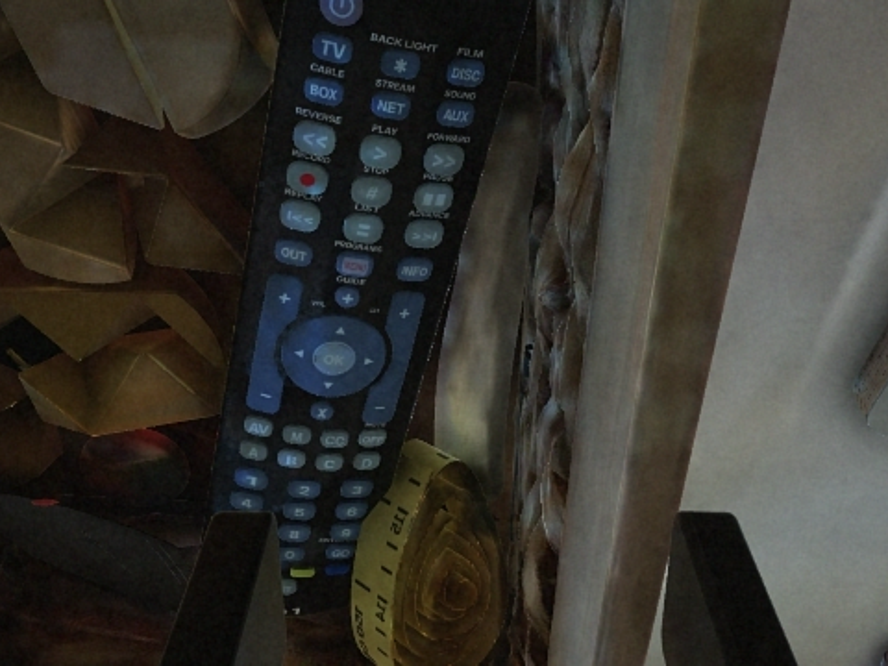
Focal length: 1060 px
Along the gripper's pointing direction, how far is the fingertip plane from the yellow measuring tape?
130 mm
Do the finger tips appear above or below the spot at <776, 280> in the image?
below
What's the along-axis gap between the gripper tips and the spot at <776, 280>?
164 mm
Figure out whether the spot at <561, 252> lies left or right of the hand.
right
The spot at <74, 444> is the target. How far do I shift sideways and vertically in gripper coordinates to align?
116 mm to the left and 85 mm down
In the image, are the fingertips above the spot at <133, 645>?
yes
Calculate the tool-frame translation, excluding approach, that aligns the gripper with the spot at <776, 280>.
88 mm to the right and 31 mm down
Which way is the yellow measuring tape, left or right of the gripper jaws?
left
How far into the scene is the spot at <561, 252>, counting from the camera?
235 mm
